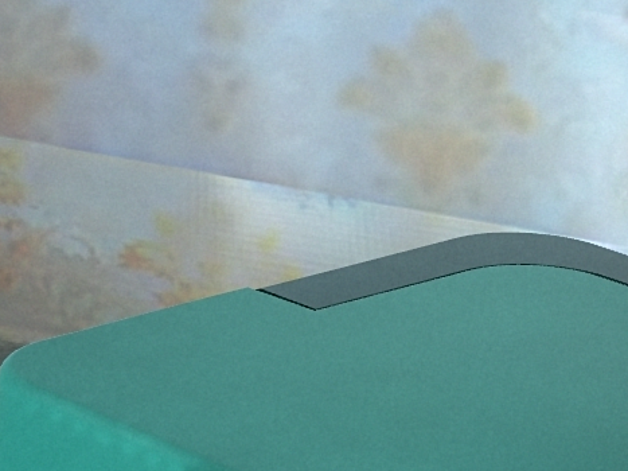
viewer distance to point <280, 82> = 100 centimeters
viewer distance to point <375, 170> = 100 centimeters
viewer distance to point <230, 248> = 102 centimeters
